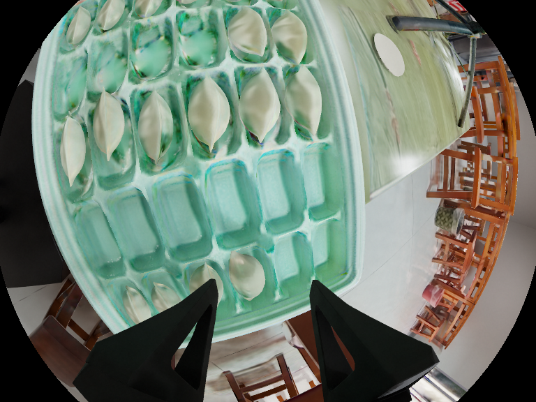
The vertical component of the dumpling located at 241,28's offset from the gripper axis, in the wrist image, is 162 millimeters up.
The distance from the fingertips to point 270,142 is 96 millimeters.
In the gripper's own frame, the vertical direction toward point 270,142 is up.
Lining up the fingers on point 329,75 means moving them 50 millimeters right and 132 millimeters up.
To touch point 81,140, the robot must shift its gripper 122 millimeters left, 93 millimeters up and 10 millimeters forward.
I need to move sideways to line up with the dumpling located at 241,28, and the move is 15 millimeters left.
